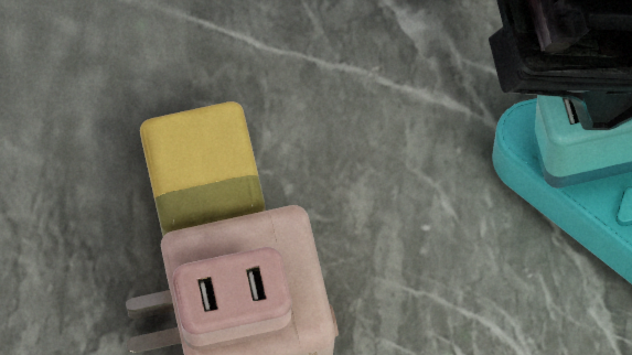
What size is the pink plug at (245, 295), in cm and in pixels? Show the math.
Actual size ≈ 4.1 cm
Edges: (177, 310), (288, 286)
Size in the image = √((288 − 177)² + (310 − 286)²) = 114 px
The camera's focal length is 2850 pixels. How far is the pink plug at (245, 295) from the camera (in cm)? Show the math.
Depth = focal length × actual size / size in the image = 2850 × 4.1 / 114 = 102.5 cm
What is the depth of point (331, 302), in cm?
114.5
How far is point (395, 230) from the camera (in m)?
1.152
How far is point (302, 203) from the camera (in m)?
1.153
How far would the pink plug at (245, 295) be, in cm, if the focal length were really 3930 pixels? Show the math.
Depth = focal length × actual size / size in the image = 3930 × 4.1 / 114 = 141.3 cm
